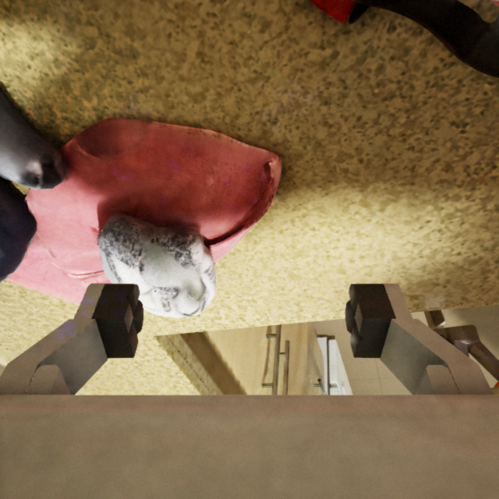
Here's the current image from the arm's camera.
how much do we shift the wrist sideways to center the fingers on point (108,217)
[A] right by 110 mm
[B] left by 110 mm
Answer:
[B]
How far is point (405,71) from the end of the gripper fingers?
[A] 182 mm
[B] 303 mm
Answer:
[A]
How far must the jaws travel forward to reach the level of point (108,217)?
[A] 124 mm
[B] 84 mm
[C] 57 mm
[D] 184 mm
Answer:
[D]
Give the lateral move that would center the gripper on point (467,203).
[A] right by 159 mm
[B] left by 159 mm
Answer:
[A]
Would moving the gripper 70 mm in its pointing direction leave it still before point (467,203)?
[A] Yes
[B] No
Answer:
[A]
